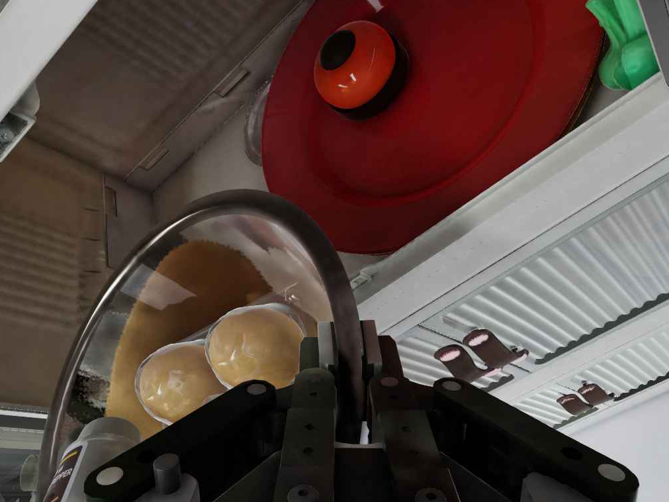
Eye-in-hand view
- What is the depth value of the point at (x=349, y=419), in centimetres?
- 17.5 cm
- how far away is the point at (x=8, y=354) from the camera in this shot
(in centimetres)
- 39.0 cm
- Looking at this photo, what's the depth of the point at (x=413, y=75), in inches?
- 15.6 in
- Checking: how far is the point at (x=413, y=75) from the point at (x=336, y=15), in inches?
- 3.8 in
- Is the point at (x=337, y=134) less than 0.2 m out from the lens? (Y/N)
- N
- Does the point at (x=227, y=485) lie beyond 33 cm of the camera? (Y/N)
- N
